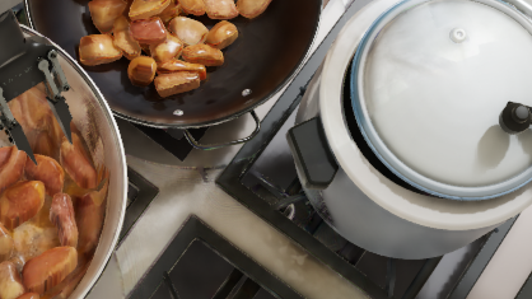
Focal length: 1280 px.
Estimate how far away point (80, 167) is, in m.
1.382
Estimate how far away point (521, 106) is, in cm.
122.1
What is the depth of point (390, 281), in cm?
143.9
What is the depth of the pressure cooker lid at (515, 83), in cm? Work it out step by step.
Physical size ≈ 19.3 cm
Endpoints: (508, 193), (520, 11)
Size in pixels = √((520 - 508)² + (193 - 11)²) = 182 px
Distance from the camera = focal length × physical size / size in pixels = 1280 × 19.3 / 182 = 135.7 cm
